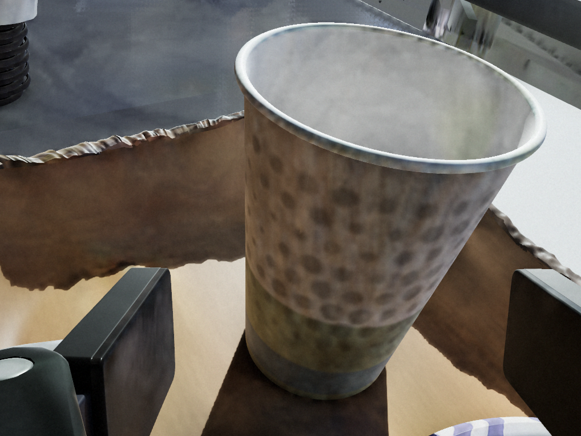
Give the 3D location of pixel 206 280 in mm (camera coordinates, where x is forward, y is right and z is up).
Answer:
(243, -38, -28)

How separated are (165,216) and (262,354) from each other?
0.311ft

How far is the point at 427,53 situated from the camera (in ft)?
0.618

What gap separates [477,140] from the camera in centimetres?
18.2

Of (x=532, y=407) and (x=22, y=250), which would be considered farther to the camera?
(x=22, y=250)

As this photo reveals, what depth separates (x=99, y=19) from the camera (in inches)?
20.12

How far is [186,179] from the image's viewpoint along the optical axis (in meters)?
0.271

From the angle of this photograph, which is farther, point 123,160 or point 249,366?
point 123,160

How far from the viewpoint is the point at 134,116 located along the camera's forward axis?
14.97 inches

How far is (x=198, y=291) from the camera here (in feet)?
0.778

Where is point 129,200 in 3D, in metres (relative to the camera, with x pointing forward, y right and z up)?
(0.255, -0.076, 0.008)

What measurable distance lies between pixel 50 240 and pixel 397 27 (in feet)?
1.647

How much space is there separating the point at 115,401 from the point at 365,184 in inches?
3.19

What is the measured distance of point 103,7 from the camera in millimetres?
536

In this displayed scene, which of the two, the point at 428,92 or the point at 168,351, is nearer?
the point at 168,351

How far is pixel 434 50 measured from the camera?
187 millimetres

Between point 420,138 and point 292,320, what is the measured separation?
0.082 meters

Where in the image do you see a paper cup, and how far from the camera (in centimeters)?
(404, 192), 13.0 centimeters
